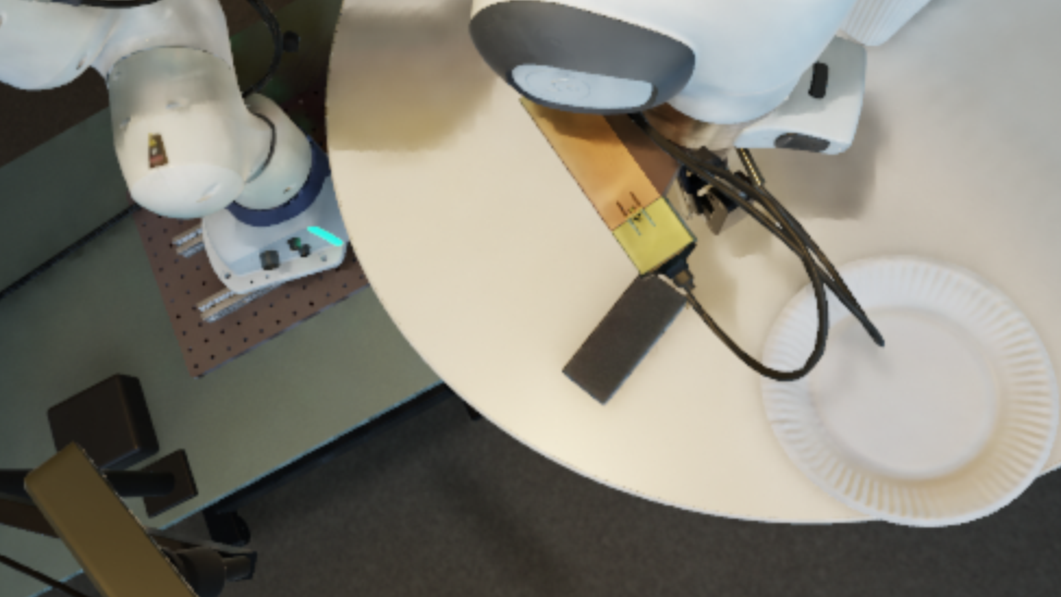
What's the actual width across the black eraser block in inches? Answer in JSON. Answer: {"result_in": 2.0}
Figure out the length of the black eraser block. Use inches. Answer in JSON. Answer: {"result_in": 4.9}
